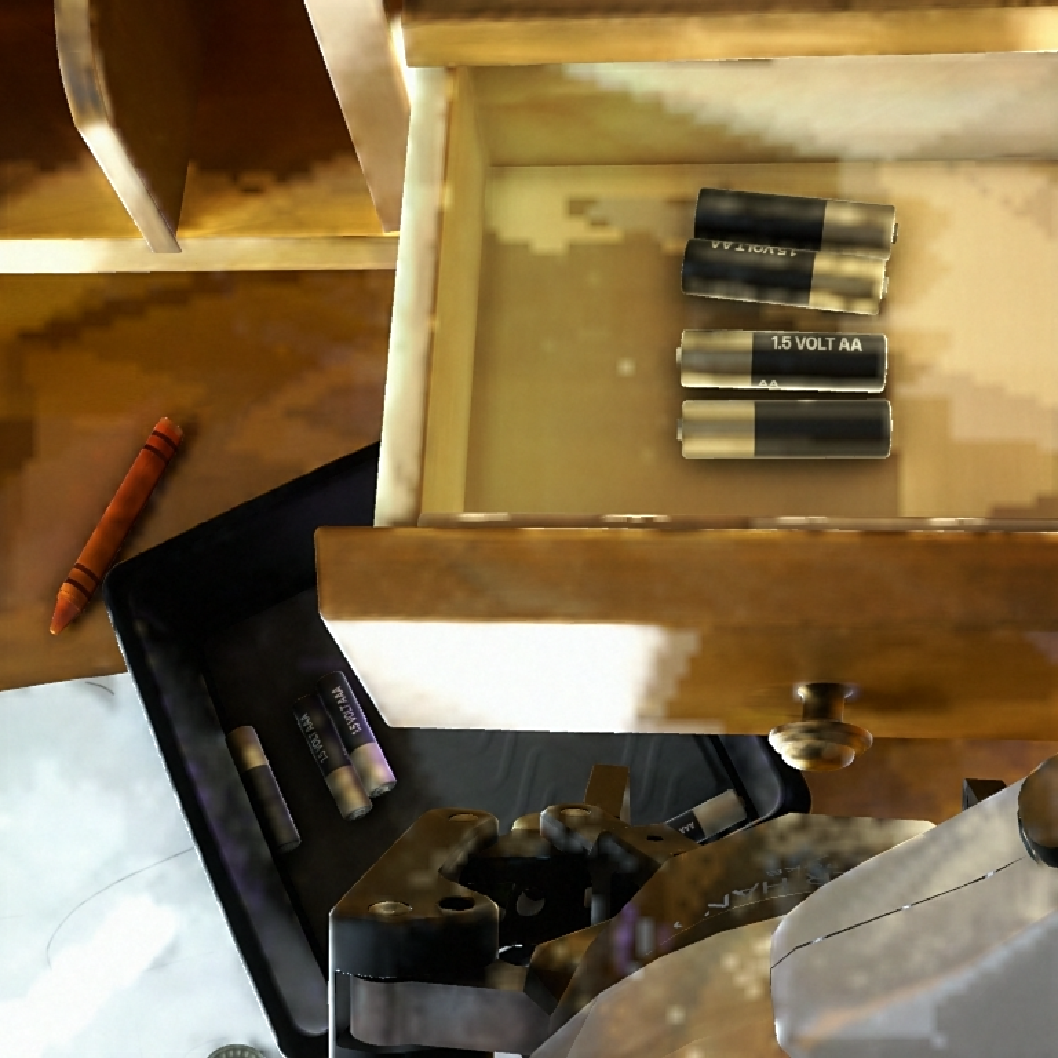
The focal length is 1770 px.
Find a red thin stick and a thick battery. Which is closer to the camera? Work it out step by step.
Red thin stick: at (101, 548), depth ≈ 62.0 cm
Thick battery: at (734, 418), depth ≈ 41.6 cm
Comparison: 41.6 < 62.0
Answer: thick battery
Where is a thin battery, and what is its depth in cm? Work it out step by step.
Location: (273, 803)
Edge pixels: (237, 727), (287, 851)
Apparent size = sqrt((287 - 237)^2 + (851 - 727)^2) = 134 px
Actual size ≈ 4.4 cm
Depth = focal length * actual size / apparent size = 1770 * 4.4 / 134 = 58.1 cm
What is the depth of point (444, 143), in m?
0.398
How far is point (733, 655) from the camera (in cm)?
36.1
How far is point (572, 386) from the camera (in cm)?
43.5
